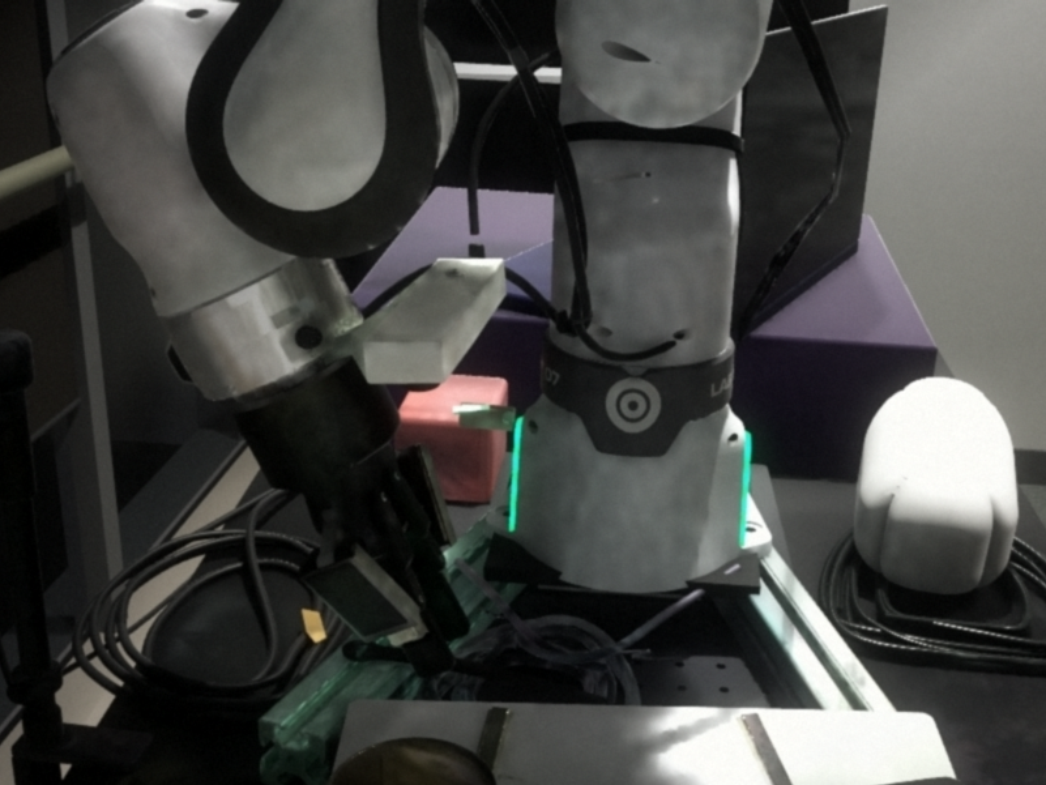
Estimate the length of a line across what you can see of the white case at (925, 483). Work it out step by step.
Physical size ≈ 10.8 cm
Opposite edges: (859, 472), (1017, 498)
Size in the image = √((1017 - 859)² + (498 - 472)²) = 160 px
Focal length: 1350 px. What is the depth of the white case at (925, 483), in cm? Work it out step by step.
Depth = focal length × physical size / size in the image = 1350 × 10.8 / 160 = 91.1 cm
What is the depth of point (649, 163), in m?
0.780
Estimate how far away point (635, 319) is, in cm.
76.7
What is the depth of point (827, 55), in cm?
109.0
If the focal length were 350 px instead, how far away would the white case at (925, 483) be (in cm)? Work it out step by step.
Depth = focal length × physical size / size in the image = 350 × 10.8 / 160 = 23.6 cm
